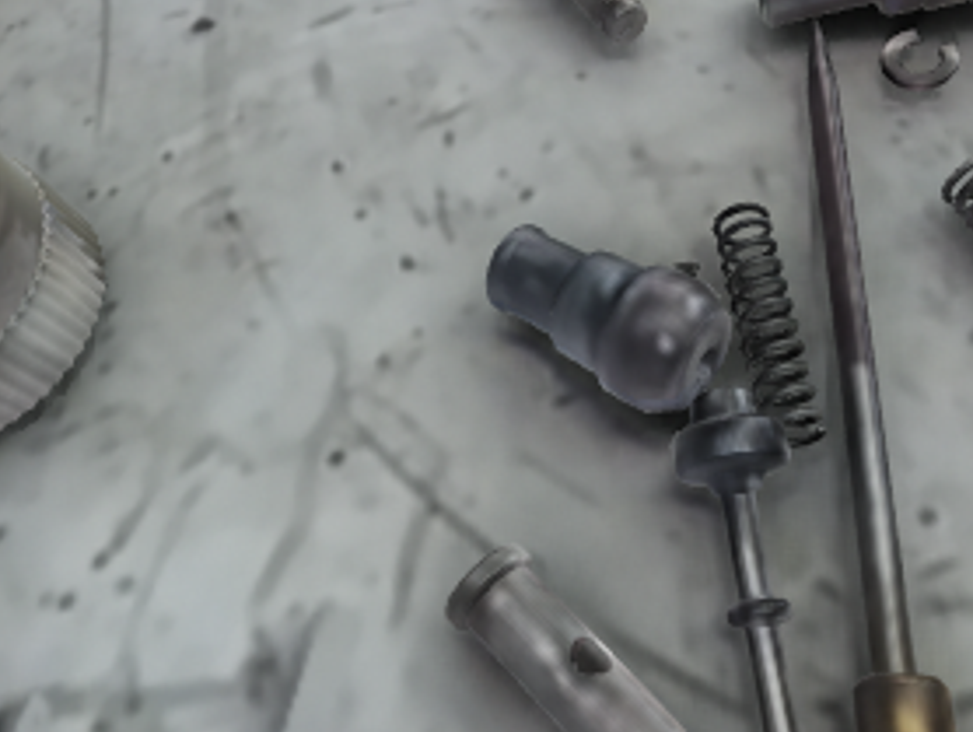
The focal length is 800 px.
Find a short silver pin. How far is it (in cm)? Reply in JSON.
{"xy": [509, 618], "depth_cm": 6.6}
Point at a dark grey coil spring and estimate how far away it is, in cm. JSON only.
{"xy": [792, 401], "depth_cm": 7.7}
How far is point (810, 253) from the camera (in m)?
0.084
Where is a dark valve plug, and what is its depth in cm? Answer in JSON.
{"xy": [621, 309], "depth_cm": 7.0}
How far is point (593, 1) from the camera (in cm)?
9.6
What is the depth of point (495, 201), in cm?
9.3
